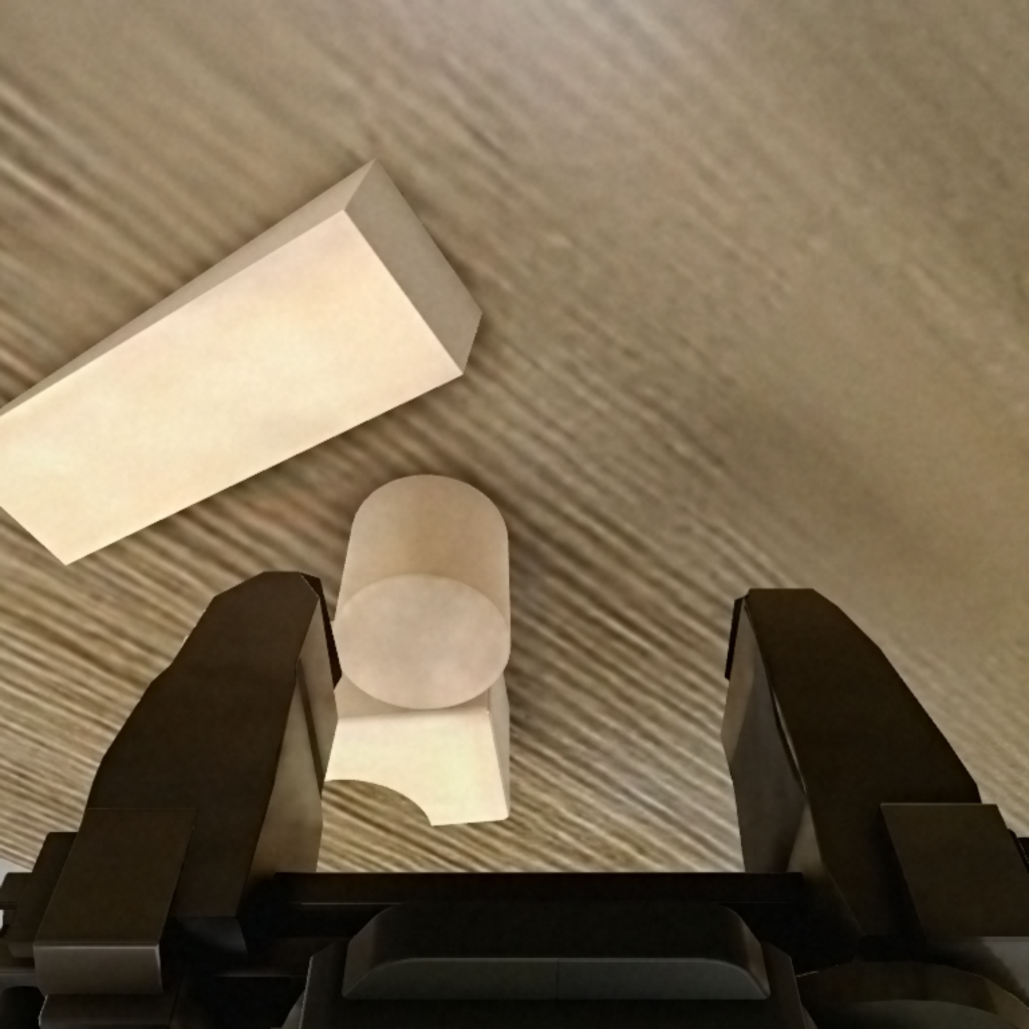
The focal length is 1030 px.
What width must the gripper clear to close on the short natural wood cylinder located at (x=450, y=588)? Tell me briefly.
2.7 cm or so.

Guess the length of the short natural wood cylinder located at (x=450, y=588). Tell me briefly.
Around 4.0 cm long.

